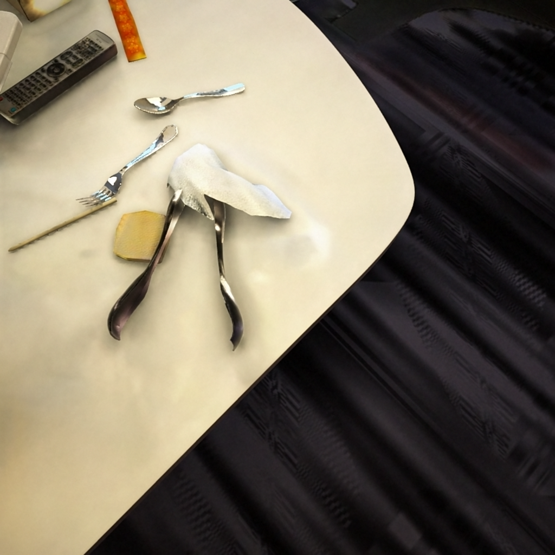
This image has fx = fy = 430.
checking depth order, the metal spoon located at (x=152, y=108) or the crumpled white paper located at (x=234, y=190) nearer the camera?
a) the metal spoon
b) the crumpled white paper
b) the crumpled white paper
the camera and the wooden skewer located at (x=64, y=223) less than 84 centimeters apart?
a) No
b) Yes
b) Yes
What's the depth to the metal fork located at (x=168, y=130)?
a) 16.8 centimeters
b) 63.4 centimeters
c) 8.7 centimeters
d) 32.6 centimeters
b) 63.4 centimeters
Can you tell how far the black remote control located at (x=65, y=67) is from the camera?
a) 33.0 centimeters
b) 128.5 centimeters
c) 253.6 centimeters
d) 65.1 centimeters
d) 65.1 centimeters
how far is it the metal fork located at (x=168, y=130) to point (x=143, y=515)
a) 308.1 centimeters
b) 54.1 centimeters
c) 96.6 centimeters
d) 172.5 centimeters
c) 96.6 centimeters
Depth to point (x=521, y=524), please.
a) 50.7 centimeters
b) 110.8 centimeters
b) 110.8 centimeters
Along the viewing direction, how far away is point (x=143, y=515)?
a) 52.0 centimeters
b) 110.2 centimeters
b) 110.2 centimeters
